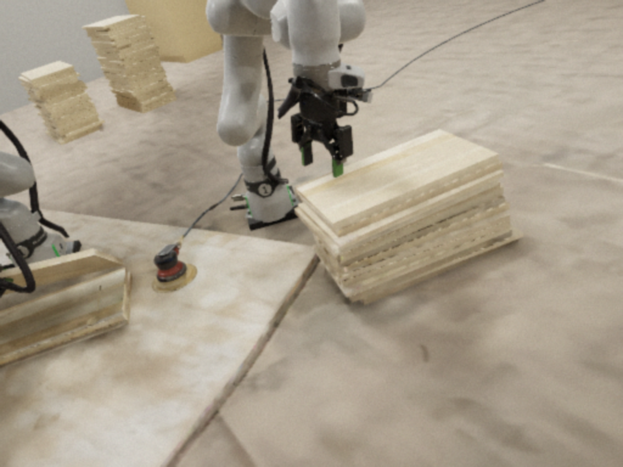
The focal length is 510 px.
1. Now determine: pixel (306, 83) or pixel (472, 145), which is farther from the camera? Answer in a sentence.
Of pixel (306, 83) and pixel (472, 145), the one sitting further away is pixel (472, 145).
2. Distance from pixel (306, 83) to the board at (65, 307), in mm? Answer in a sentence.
Taking depth into account, the board at (65, 307) and pixel (306, 83) are 993 mm apart.
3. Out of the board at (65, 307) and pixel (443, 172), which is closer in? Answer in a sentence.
Looking at the board at (65, 307) and pixel (443, 172), the camera sits closer to pixel (443, 172).
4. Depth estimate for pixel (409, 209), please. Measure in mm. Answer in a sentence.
From the viewpoint of this photo, pixel (409, 209) is 1173 mm away.
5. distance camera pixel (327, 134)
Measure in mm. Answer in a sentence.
The depth at pixel (327, 134) is 975 mm.
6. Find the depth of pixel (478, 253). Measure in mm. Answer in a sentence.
The picture puts pixel (478, 253) at a depth of 1274 mm.
